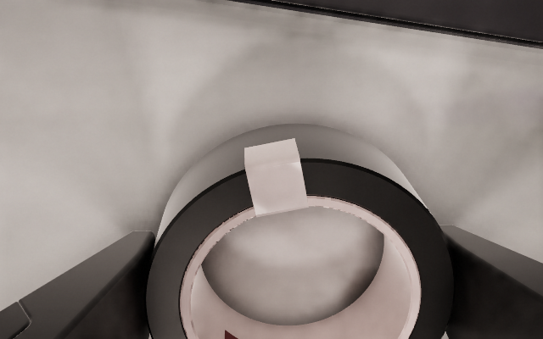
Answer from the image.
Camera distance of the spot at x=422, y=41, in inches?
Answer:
4.1
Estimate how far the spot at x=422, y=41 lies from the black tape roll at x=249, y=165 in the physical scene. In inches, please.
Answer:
1.7
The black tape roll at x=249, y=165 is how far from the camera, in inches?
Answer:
3.4
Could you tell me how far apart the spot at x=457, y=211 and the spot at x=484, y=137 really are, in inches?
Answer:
0.6
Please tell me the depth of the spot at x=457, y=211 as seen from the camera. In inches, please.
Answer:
4.6
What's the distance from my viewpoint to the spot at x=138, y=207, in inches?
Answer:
4.4
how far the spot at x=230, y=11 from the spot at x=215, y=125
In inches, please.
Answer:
0.8
